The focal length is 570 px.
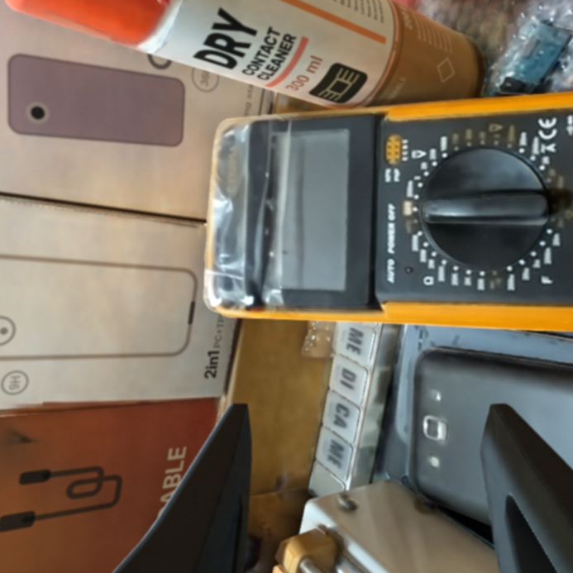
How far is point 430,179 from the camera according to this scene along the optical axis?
211 millimetres

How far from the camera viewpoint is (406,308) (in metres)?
0.216

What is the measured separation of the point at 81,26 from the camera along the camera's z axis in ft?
0.630

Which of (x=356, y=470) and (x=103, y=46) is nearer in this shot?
(x=103, y=46)

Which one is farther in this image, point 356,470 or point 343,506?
point 356,470

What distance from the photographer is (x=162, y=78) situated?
0.268 m

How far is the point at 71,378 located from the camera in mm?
275

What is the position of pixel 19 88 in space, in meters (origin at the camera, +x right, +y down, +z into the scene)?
(-0.110, -0.082, 0.238)

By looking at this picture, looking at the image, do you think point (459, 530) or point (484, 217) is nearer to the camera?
point (484, 217)

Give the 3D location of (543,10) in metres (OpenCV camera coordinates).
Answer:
(0.118, -0.126, 0.248)

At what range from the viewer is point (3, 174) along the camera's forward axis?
0.242 meters

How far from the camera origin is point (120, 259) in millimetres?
276

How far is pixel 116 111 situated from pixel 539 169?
0.601 ft

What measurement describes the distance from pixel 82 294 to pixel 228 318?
78 millimetres

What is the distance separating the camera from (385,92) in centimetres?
24.8

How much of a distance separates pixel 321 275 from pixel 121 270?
10.5 cm

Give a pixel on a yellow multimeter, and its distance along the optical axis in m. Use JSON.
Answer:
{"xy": [404, 235], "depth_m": 0.218}

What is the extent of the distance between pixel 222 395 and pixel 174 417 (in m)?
0.028
